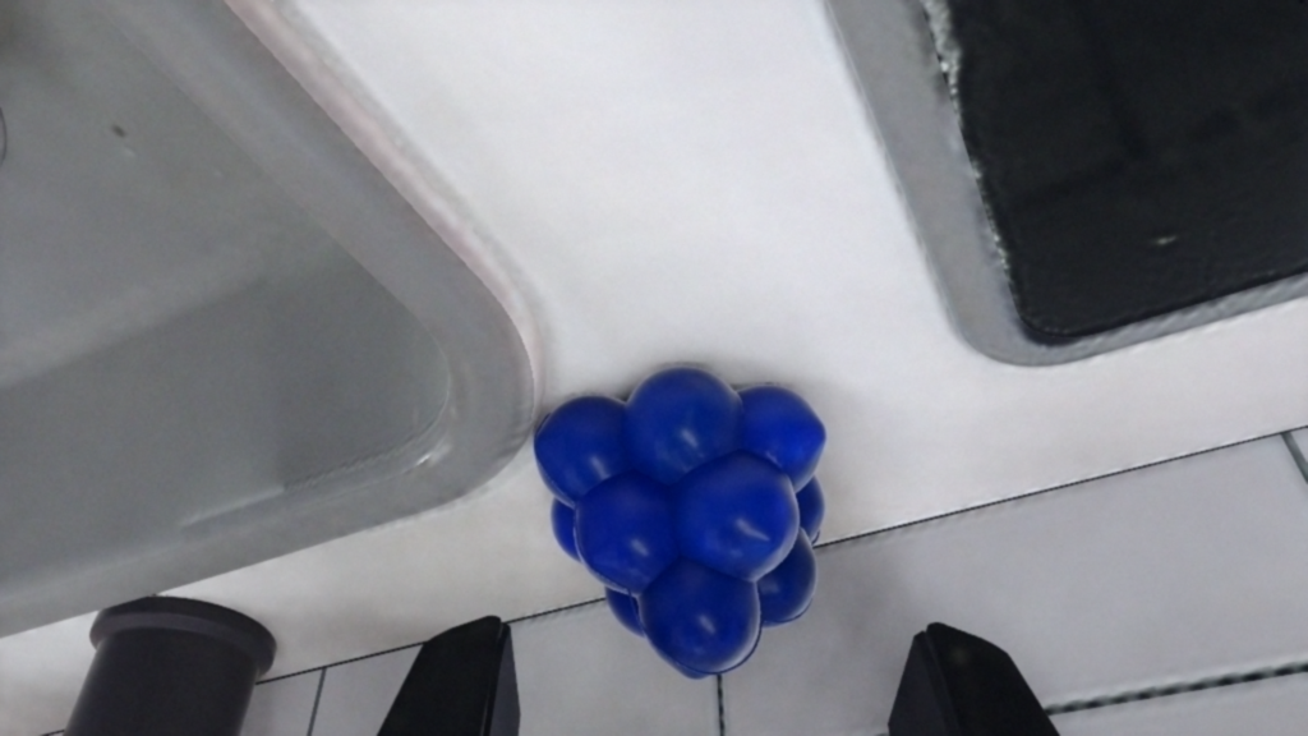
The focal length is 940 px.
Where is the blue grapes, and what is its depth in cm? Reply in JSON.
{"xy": [654, 468], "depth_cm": 13.1}
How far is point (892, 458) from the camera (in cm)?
15.5
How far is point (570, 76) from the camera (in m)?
0.101
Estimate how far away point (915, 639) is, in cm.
12.0
